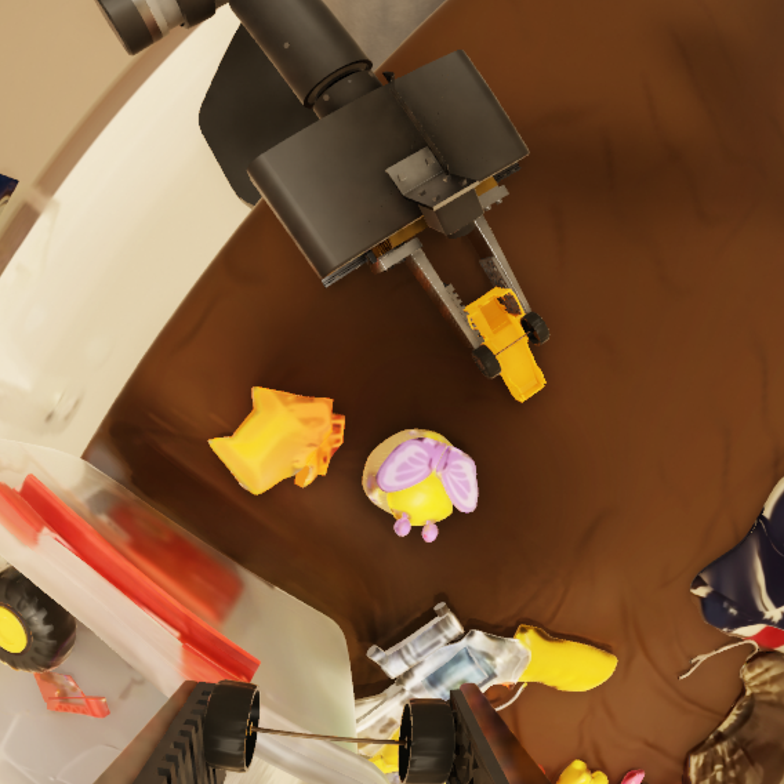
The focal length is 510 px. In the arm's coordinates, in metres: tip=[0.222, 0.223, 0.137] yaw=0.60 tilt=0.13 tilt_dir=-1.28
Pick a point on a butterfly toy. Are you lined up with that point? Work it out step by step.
Butterfly toy: at (399, 468)
Spot straight below the gripper: (352, 504)
Error right in the picture: about 0.026 m
Error up in the picture: about 0.028 m
Picture right, in the arm's axes = (cos(yaw), sin(yaw)) = (cos(0.60), sin(0.60)) = (0.825, 0.565)
Picture up, in the arm's axes = (-sin(yaw), cos(yaw)) = (-0.565, 0.825)
Move = error right * picture right + error up * picture up = 0.026 * (0.825, 0.565) + 0.028 * (-0.565, 0.825) = (0.006, 0.038) m
Target = tip + move = (0.222, 0.223) + (0.006, 0.038) = (0.228, 0.261) m
Distance to move = sqrt(0.006^2 + 0.038^2) = 0.038 m
Lined up (within 0.02 m)? 0.038 >= 0.02, so no
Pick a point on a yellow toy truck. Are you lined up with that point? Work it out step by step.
Yellow toy truck: at (507, 347)
Spot straight below the gripper: (352, 504)
Error right in the picture: about 0.090 m
Error up in the picture: about 0.095 m
Picture right, in the arm's axes = (cos(yaw), sin(yaw)) = (cos(0.60), sin(0.60)) = (0.825, 0.565)
Picture up, in the arm's axes = (-sin(yaw), cos(yaw)) = (-0.565, 0.825)
Move = error right * picture right + error up * picture up = 0.090 * (0.825, 0.565) + 0.095 * (-0.565, 0.825) = (0.021, 0.129) m
Target = tip + move = (0.222, 0.223) + (0.021, 0.129) = (0.243, 0.352) m
Distance to move = sqrt(0.021^2 + 0.129^2) = 0.131 m
Lined up (within 0.02 m)? 0.131 >= 0.02, so no
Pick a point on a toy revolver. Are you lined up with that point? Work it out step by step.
Toy revolver: at (476, 656)
Spot straight below the gripper: (352, 504)
Error right in the picture: about 0.080 m
Error up in the picture: about -0.099 m
Picture right, in the arm's axes = (cos(yaw), sin(yaw)) = (cos(0.60), sin(0.60)) = (0.825, 0.565)
Picture up, in the arm's axes = (-sin(yaw), cos(yaw)) = (-0.565, 0.825)
Move = error right * picture right + error up * picture up = 0.080 * (0.825, 0.565) + (-0.099) * (-0.565, 0.825) = (0.122, -0.036) m
Target = tip + move = (0.222, 0.223) + (0.122, -0.036) = (0.344, 0.187) m
Distance to move = sqrt(0.122^2 + (-0.036)^2) = 0.127 m
Lined up (within 0.02 m)? 0.127 >= 0.02, so no
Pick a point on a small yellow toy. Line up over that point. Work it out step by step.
Small yellow toy: at (577, 770)
Spot straight below the gripper: (352, 504)
Error right in the picture: about 0.179 m
Error up in the picture: about -0.228 m
Picture right, in the arm's axes = (cos(yaw), sin(yaw)) = (cos(0.60), sin(0.60)) = (0.825, 0.565)
Picture up, in the arm's axes = (-sin(yaw), cos(yaw)) = (-0.565, 0.825)
Move = error right * picture right + error up * picture up = 0.179 * (0.825, 0.565) + (-0.228) * (-0.565, 0.825) = (0.276, -0.087) m
Target = tip + move = (0.222, 0.223) + (0.276, -0.087) = (0.498, 0.136) m
Distance to move = sqrt(0.276^2 + (-0.087)^2) = 0.289 m
Lined up already (within 0.02 m)? 0.289 >= 0.02, so no
